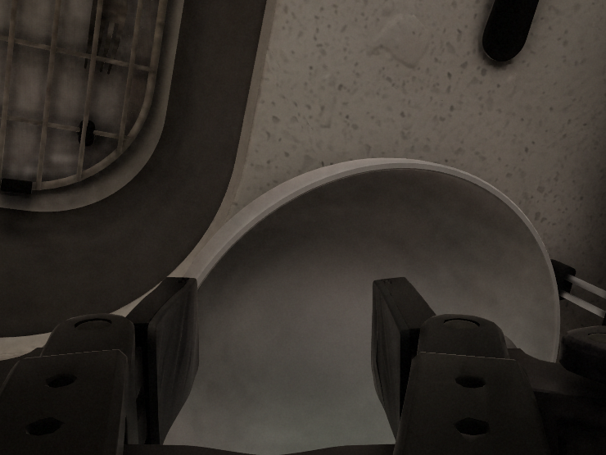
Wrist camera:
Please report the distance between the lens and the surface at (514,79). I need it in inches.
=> 11.6in
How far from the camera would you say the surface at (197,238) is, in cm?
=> 28.8cm
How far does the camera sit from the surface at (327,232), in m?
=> 0.272m
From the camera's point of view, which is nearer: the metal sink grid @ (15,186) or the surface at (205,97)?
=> the surface at (205,97)
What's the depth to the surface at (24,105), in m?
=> 0.435m
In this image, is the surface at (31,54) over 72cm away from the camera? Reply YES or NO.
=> NO
